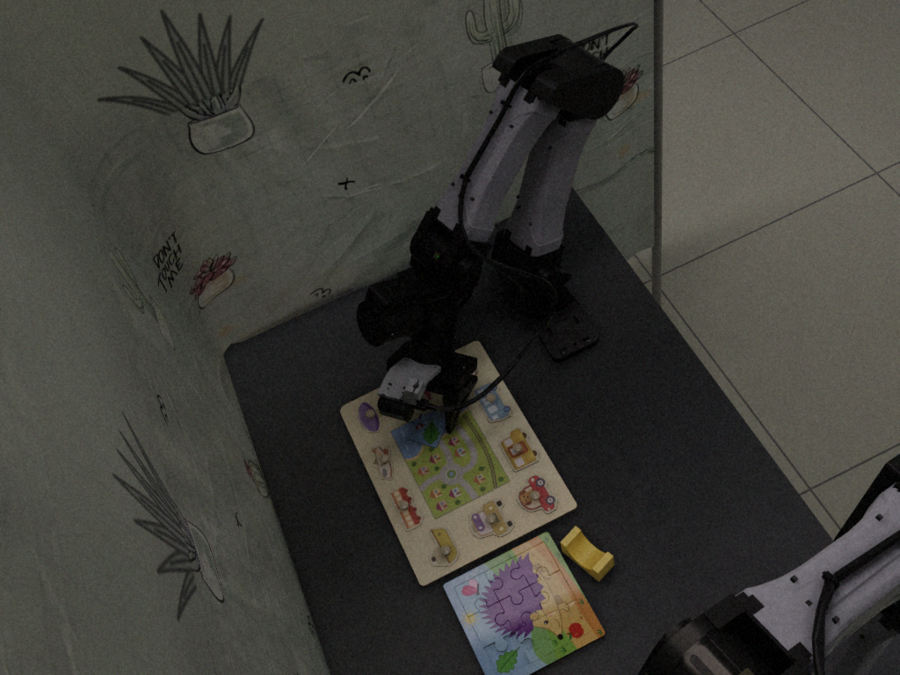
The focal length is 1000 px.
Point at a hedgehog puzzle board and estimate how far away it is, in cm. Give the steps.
Position in the image: (519, 659)
Endpoints: (468, 639), (577, 583)
Apparent size = √((577 − 468)² + (639 − 583)²) = 123 px
Real size ≈ 14.3 cm
Depth = focal length × real size ÷ apparent size = 1000 × 14.3 ÷ 123 = 116.3 cm
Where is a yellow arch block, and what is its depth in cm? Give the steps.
Position in the image: (599, 569)
Endpoints: (566, 535), (608, 571)
Apparent size = √((608 − 566)² + (571 − 535)²) = 55 px
Real size ≈ 6.4 cm
Depth = focal length × real size ÷ apparent size = 1000 × 6.4 ÷ 55 = 116.4 cm
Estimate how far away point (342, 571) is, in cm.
124.4
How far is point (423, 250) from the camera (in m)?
1.18
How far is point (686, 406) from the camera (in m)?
1.29
